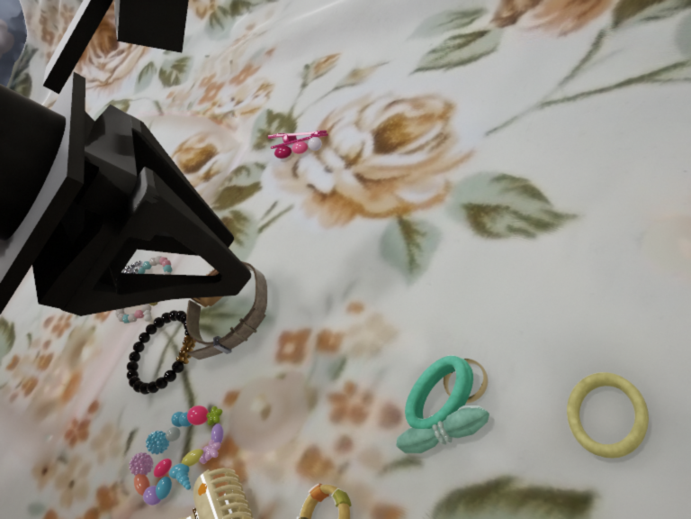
<question>the pink hair clip near (316, 135) vs the colourful chunky bead bracelet near (181, 473), which is further away</question>
<answer>The pink hair clip</answer>
<question>Could you estimate how much farther the pastel bead bracelet near (138, 314) is from the camera than the green bow hair tie near (462, 420)?</question>
<answer>19.3 cm</answer>
<question>depth of the yellow hair tie near (592, 378)</question>
<answer>23.3 cm</answer>
